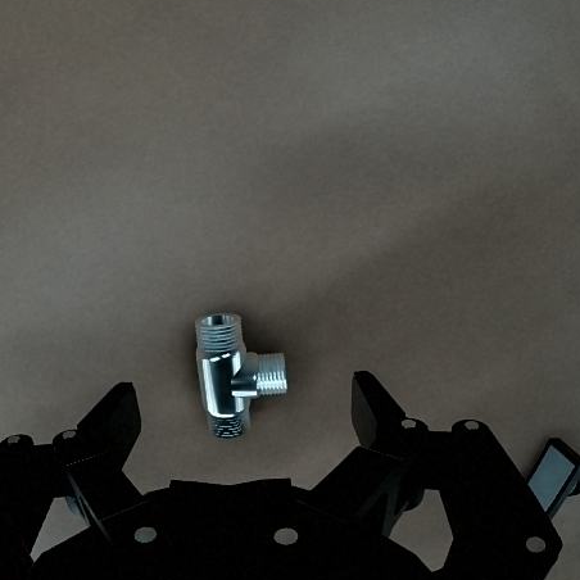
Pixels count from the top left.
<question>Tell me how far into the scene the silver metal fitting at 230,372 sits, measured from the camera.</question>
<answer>~16 centimeters</answer>
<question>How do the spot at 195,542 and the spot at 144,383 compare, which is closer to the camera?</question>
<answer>The spot at 195,542</answer>
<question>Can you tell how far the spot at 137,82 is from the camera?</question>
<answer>~15 centimeters</answer>
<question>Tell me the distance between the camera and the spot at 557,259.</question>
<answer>~19 centimeters</answer>
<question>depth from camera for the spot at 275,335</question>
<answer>~19 centimeters</answer>
